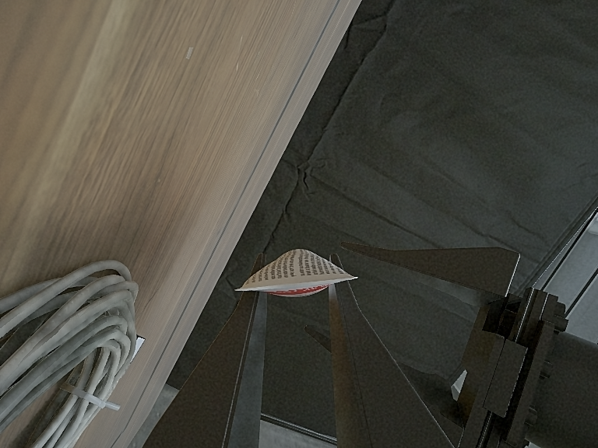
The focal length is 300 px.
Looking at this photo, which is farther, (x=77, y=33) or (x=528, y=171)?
(x=528, y=171)

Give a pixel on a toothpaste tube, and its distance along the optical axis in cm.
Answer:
[306,277], 9.0 cm

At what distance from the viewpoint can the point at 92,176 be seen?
0.120m

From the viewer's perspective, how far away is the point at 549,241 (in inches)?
34.44

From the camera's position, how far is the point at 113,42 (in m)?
0.097

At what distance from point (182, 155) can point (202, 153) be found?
0.101 ft

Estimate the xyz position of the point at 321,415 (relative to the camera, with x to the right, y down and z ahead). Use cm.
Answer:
(8.0, 67.0, 103.1)

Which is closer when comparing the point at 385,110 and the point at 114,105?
the point at 114,105

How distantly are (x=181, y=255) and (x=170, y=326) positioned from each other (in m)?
0.200

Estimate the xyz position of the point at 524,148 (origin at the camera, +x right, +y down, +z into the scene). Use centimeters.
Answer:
(61.7, -20.8, 80.9)

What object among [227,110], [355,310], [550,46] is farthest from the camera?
[550,46]

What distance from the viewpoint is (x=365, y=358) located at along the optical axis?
0.284 feet

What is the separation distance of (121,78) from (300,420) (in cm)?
118.1

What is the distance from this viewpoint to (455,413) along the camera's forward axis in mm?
135

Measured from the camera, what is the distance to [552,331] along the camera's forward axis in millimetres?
116

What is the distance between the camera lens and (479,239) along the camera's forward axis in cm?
89.0

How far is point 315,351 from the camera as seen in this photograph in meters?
0.964

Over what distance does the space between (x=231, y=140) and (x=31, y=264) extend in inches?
7.40
